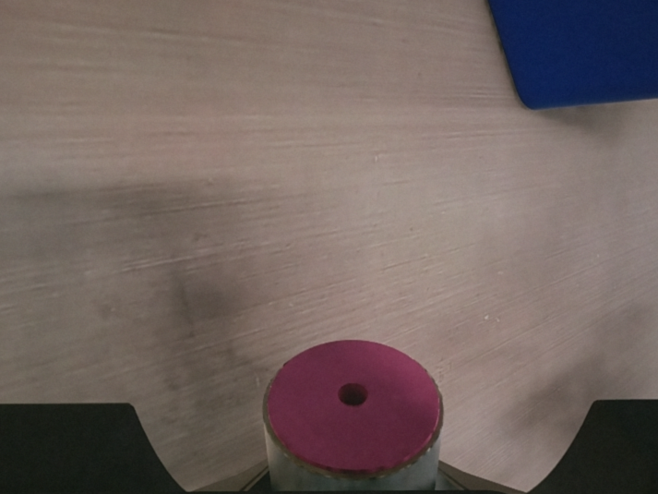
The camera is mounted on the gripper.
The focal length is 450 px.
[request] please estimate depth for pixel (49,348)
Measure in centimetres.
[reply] 18.7 centimetres.
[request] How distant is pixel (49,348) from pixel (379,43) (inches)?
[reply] 9.3 inches.
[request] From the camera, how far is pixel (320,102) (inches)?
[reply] 10.0 inches.
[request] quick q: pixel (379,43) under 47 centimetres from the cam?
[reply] Yes.
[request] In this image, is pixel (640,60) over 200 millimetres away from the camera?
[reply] Yes.
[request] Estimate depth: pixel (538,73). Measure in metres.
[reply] 0.335 metres.
